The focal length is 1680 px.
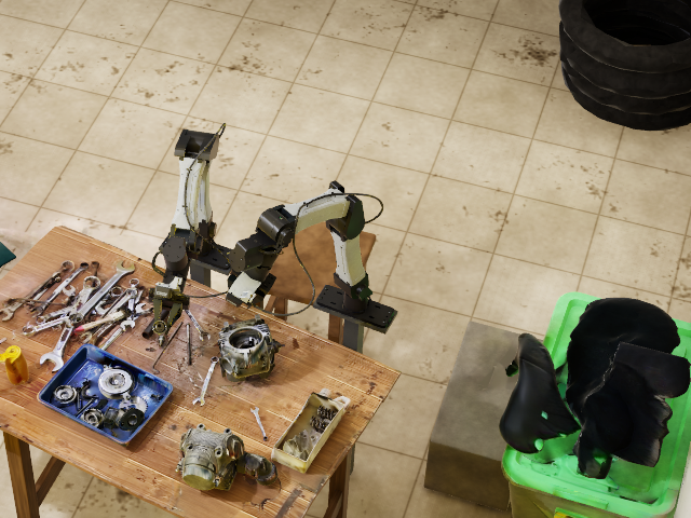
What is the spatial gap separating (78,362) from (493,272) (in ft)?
5.791

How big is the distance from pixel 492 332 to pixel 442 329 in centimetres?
33.5

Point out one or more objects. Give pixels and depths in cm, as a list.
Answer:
- blue parts tray [84, 357]: 426.1 cm
- round metal cover [116, 384]: 417.6 cm
- squeeze bottle [16, 357]: 414.4 cm
- cut jerry can [293, 431]: 414.1 cm

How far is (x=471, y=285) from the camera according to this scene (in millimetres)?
5505

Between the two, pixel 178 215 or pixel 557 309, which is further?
pixel 557 309

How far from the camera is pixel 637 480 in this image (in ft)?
14.874

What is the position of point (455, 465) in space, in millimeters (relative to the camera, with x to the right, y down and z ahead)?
(314, 592, 4810)

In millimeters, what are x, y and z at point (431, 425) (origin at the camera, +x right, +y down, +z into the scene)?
(260, 506, 5098)

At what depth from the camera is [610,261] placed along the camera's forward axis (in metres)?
5.608

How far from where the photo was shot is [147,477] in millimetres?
4033

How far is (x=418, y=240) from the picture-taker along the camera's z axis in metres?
5.637

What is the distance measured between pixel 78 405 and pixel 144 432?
0.183 metres

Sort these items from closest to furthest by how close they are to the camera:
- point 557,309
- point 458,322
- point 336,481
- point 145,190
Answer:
point 336,481 < point 557,309 < point 458,322 < point 145,190

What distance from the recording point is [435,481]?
16.054 feet

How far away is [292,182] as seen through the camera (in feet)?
19.029

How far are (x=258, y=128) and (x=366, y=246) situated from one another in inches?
45.82

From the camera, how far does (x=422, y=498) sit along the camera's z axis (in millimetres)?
4913

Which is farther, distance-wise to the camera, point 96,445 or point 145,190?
point 145,190
